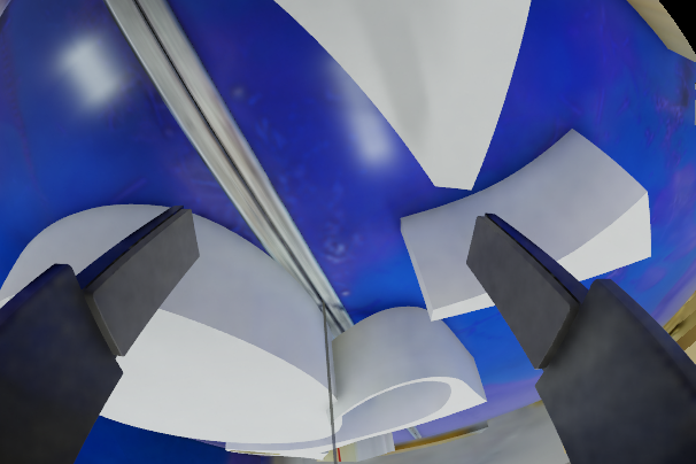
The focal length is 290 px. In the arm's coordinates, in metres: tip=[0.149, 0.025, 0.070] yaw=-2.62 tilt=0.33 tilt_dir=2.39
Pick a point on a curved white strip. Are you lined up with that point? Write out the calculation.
Curved white strip: at (437, 379)
Spot straight below the gripper: (316, 98)
Offset right in the picture ≈ 0.140 m
Offset up in the picture ≈ -0.281 m
Picture right, in the arm's axes = (cos(yaw), sin(yaw)) = (cos(-2.62), sin(-2.62)) = (-0.867, -0.498)
Picture up, in the arm's axes = (-sin(yaw), cos(yaw)) = (0.498, -0.867)
Move = offset right × picture right + offset up × picture up = 0.140 × (-0.867, -0.498) + (-0.281) × (0.498, -0.867) = (-0.261, 0.174) m
New position = tip + move = (0.149, 0.025) + (-0.261, 0.174) = (-0.112, 0.199) m
Distance to move = √((-0.261)² + 0.174²) = 0.314 m
Lined up (within 0.02 m)? 0.314 ≥ 0.02, so no
